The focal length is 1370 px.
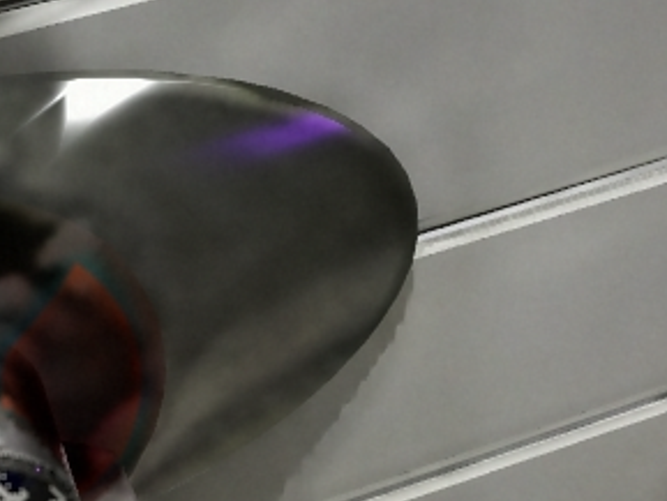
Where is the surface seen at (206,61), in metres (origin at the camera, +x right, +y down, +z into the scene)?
(-0.024, -0.035, 0.259)

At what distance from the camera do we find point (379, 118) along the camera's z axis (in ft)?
0.927

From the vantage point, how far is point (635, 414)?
1.206 feet

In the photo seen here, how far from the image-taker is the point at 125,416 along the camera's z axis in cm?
26.8

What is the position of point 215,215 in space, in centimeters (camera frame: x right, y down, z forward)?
(-2.3, -0.7, 26.2)

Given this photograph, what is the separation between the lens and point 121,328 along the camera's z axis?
0.843ft

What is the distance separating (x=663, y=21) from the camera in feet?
0.987

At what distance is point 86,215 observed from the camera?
0.245 metres

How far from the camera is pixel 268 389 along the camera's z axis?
0.294 m

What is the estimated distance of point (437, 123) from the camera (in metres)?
0.289

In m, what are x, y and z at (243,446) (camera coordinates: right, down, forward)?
(-0.020, 0.044, 0.309)

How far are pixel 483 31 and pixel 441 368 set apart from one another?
0.278 ft

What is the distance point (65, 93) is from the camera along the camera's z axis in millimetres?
244
